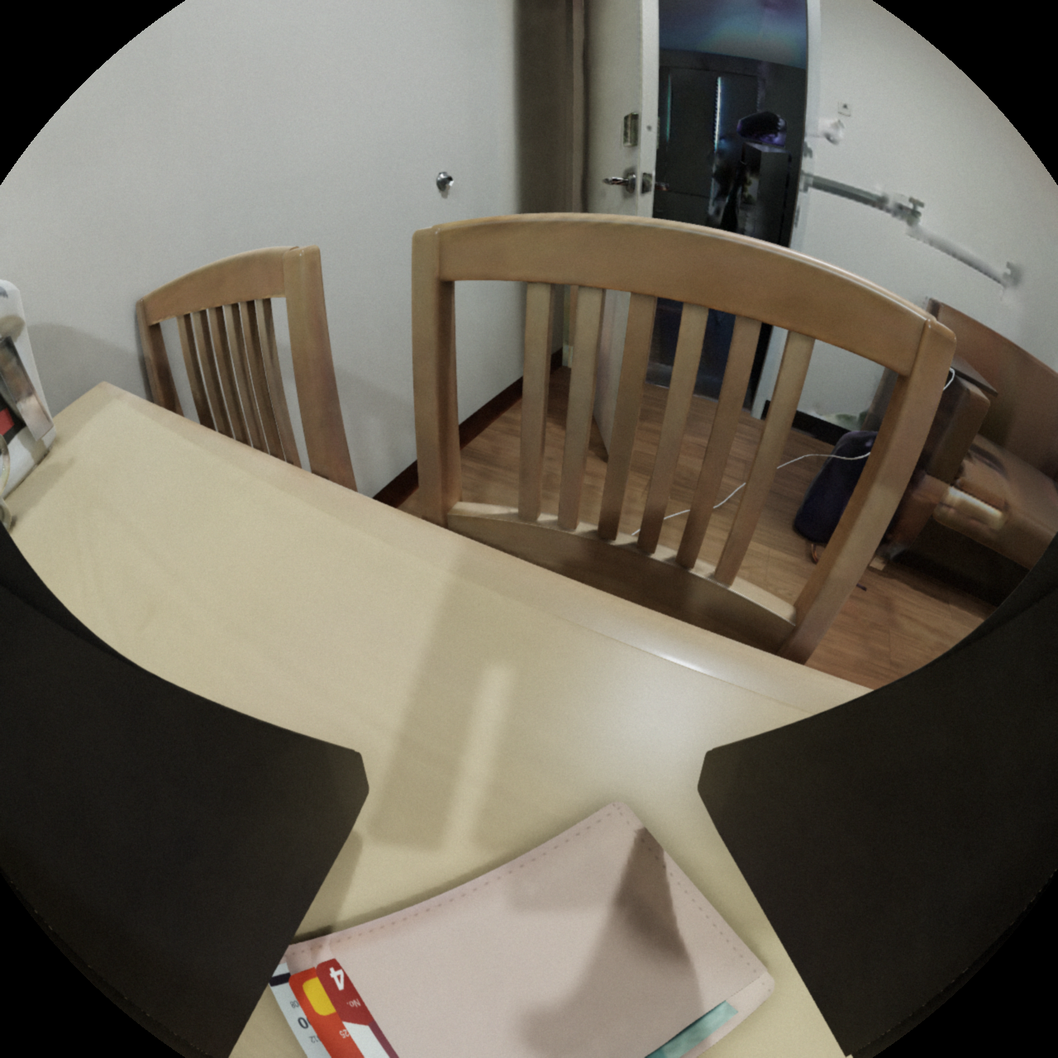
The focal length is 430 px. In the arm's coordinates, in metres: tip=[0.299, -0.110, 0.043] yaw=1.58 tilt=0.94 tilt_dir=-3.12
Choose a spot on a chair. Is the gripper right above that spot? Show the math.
Chair: at (642, 569)
Where the gripper would land: (534, 804)
Error right in the picture: about 0.119 m
Error up in the picture: about 0.279 m
Picture right, in the arm's axes = (cos(yaw), sin(yaw)) = (cos(1.58), sin(1.58)) = (-0.009, 1.000)
Picture up, in the arm's axes = (-sin(yaw), cos(yaw)) = (-1.000, -0.009)
Move = error right * picture right + error up * picture up = 0.119 * (-0.009, 1.000) + 0.279 * (-1.000, -0.009) = (-0.280, 0.116) m
New position = tip + move = (0.299, -0.110) + (-0.280, 0.116) = (0.019, 0.006) m
Distance to move = sqrt((-0.280)^2 + 0.116^2) = 0.303 m
Lined up (within 0.02 m)? 0.303 >= 0.02, so no
